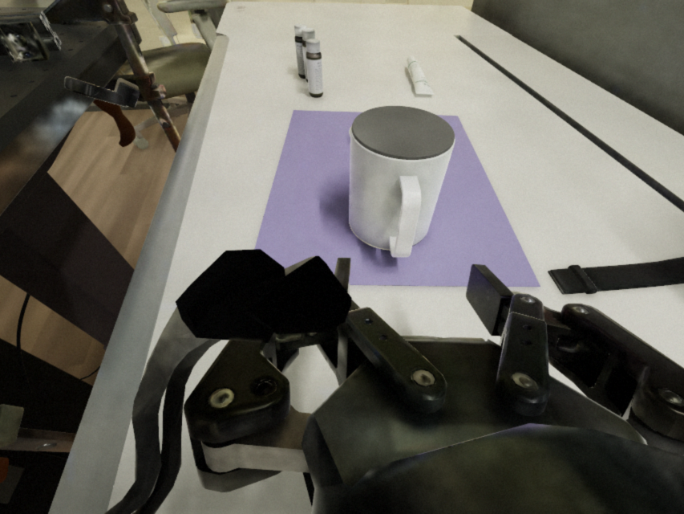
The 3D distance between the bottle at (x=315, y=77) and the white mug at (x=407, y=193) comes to 37.3cm.
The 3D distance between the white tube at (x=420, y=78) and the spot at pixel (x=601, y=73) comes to 40.8cm.
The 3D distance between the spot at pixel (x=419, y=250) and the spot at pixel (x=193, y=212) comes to 23.6cm.
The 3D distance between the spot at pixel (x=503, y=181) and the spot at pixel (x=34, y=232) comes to 51.3cm.
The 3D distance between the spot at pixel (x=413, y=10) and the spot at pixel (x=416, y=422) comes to 121.4cm.
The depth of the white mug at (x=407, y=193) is 20.9cm.
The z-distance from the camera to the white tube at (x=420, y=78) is 53.0cm.
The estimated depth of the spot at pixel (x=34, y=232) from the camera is 31.6cm.
